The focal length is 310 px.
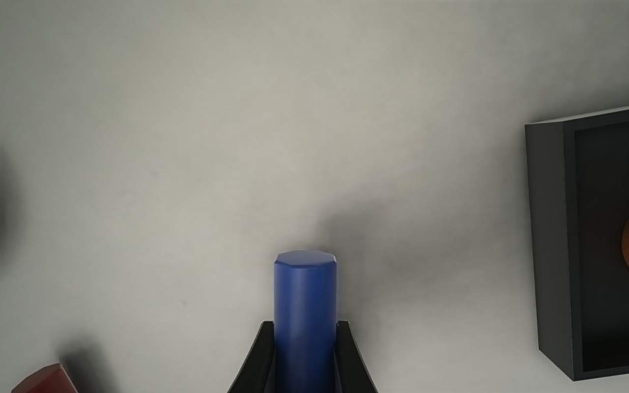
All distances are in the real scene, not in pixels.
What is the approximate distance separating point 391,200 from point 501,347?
89mm

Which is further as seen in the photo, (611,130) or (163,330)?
(163,330)

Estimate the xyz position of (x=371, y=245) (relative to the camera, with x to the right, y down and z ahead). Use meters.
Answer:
(0.025, 0.022, 0.137)

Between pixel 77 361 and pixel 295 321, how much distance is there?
12.3 cm

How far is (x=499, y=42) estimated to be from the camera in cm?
12.2

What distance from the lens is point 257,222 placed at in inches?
5.34

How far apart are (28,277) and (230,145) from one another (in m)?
0.113

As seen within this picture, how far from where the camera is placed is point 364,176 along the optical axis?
0.431 feet

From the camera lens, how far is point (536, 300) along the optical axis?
13.9 centimetres

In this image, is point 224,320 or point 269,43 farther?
point 224,320

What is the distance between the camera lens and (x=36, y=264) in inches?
5.53

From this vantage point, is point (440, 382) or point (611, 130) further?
point (440, 382)

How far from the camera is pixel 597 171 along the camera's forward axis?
0.408 ft

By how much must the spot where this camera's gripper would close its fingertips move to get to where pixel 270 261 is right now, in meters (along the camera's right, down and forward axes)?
(-0.016, -0.028, 0.015)

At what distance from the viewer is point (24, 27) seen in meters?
0.123

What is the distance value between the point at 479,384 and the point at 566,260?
0.246 ft

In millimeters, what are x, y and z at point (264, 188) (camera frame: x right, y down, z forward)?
(-22, -3, 133)

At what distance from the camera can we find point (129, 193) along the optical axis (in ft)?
0.440

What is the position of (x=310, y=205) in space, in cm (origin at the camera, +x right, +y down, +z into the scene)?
(-0.2, 0.4, 13.4)

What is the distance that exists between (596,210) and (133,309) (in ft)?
0.678

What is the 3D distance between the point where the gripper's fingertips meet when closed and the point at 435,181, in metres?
0.084

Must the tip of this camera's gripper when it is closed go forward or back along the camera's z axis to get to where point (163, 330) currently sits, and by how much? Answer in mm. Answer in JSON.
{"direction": "forward", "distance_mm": 22}

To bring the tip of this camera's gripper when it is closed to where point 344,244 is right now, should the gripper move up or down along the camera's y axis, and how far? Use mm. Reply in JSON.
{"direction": "up", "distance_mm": 36}

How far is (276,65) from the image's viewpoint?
0.408 feet

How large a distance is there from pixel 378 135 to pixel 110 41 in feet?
0.377
